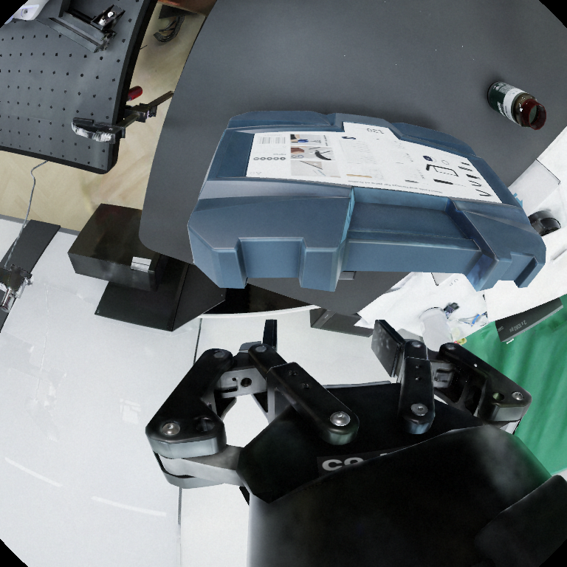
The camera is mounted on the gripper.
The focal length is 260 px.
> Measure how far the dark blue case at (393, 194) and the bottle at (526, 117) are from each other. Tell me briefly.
Best guess: 332 mm.
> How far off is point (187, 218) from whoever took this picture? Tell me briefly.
Depth: 542 mm.
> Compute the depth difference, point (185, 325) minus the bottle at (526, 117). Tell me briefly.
1150 mm farther.
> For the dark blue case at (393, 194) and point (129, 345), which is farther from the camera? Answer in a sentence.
The more distant is point (129, 345).
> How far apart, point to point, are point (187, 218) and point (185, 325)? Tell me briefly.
968 mm
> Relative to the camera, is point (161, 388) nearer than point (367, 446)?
Nope.
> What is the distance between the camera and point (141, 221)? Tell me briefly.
Roughly 538 mm.
